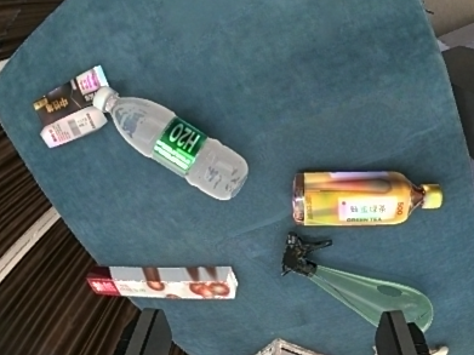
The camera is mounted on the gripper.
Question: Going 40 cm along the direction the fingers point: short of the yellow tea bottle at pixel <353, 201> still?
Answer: no

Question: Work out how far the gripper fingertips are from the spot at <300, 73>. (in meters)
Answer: 0.327 m

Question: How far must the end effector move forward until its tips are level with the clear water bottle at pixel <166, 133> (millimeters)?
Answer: 272 mm

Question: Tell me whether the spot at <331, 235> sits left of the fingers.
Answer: no

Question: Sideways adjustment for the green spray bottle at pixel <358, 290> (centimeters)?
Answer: right 12.4 cm

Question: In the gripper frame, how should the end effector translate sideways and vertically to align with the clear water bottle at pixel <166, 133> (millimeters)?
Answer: left 137 mm and down 17 mm

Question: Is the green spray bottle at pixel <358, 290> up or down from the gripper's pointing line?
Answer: down

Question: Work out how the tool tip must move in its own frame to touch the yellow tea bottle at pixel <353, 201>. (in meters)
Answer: right 0.092 m, down 0.104 m and forward 0.260 m

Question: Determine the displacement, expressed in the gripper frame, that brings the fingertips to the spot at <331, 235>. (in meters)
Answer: right 0.080 m, down 0.205 m and forward 0.323 m

